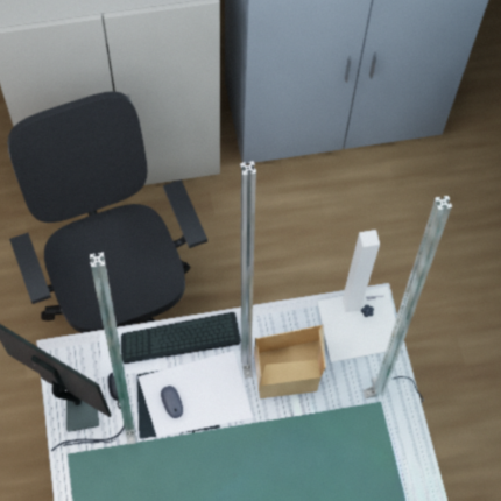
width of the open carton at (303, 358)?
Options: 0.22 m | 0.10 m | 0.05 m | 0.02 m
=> 0.22 m
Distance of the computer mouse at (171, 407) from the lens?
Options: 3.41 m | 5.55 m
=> 3.41 m
